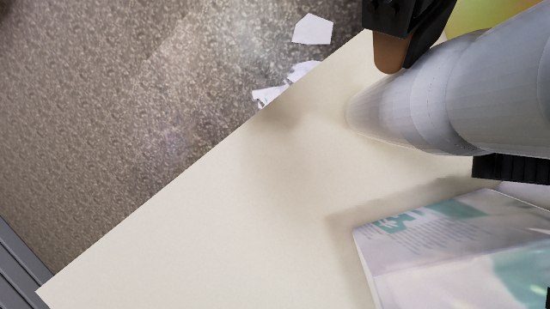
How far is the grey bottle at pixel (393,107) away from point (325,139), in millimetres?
155 mm.
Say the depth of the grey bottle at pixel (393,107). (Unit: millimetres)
91 mm.
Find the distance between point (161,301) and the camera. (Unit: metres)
0.375 m.
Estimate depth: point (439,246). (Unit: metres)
0.182 m.
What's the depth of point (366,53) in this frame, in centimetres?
21.6 cm.
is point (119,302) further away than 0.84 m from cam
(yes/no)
No.
